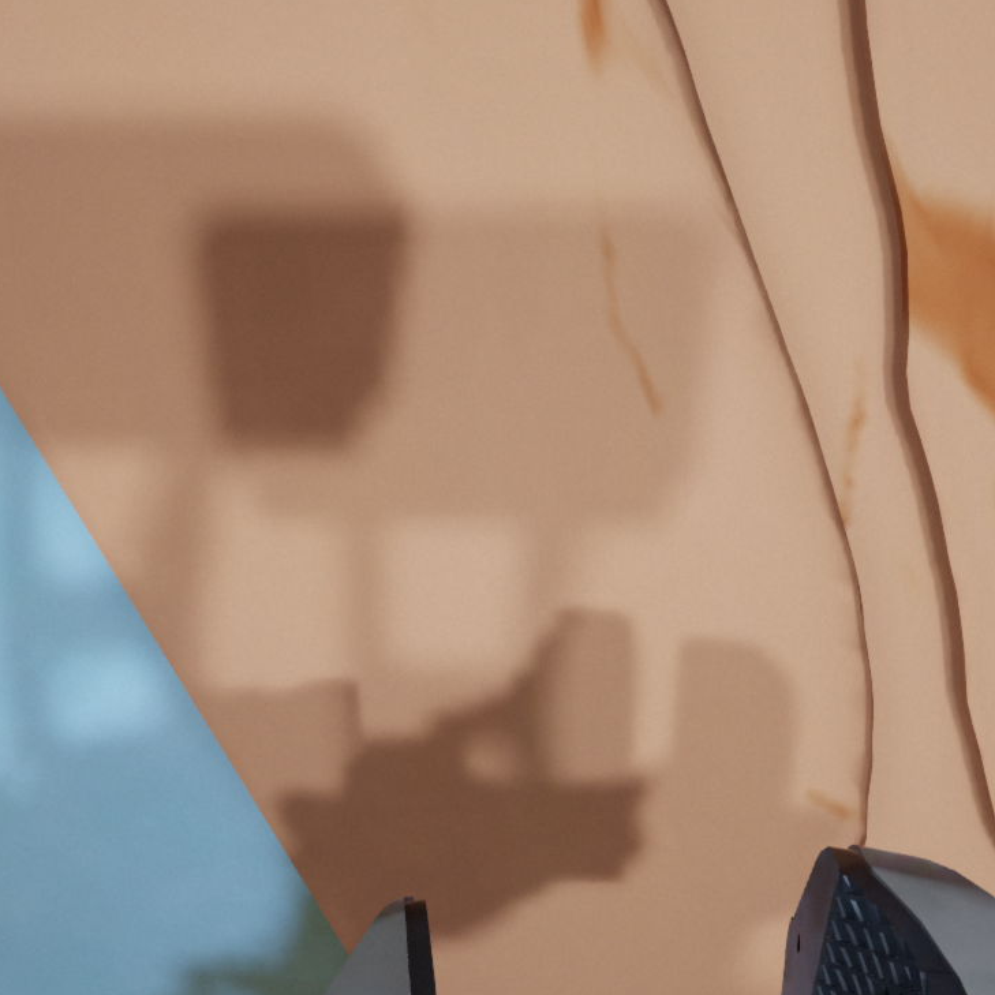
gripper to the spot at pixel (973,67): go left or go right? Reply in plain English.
The side of the gripper that the spot at pixel (973,67) is on is the right.
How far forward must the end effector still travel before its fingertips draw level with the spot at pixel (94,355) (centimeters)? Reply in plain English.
The forward distance from the fingertips along the gripper's axis to the spot at pixel (94,355) is 6.2 cm.
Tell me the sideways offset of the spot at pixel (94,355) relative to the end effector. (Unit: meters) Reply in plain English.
Lining my fingers up with the spot at pixel (94,355) takes a sideways move of 0.079 m left.
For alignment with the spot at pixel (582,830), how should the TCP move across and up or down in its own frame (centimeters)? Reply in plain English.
Aligning the claw with the spot at pixel (582,830) in the tool frame takes 0.1 cm right and 4.7 cm down.
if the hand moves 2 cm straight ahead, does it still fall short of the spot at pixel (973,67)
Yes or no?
Yes
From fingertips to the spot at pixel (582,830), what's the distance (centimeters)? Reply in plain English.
Measured at the fingertips, my distance to the spot at pixel (582,830) is 7.5 cm.
